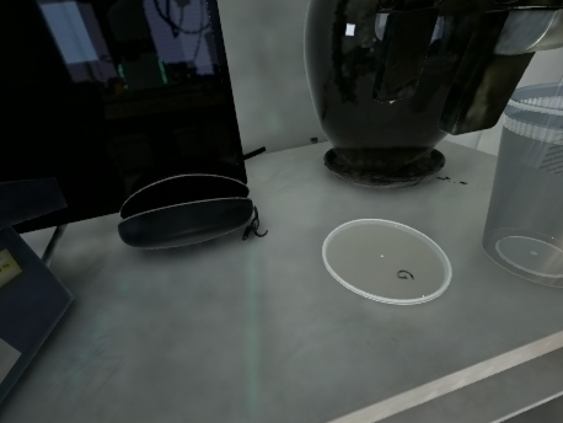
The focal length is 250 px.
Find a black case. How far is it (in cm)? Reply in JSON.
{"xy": [214, 204], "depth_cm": 26.5}
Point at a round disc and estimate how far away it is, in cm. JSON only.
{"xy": [422, 271], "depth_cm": 22.5}
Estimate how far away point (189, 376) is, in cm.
17.3
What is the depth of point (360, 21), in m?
0.246
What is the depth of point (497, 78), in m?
0.083
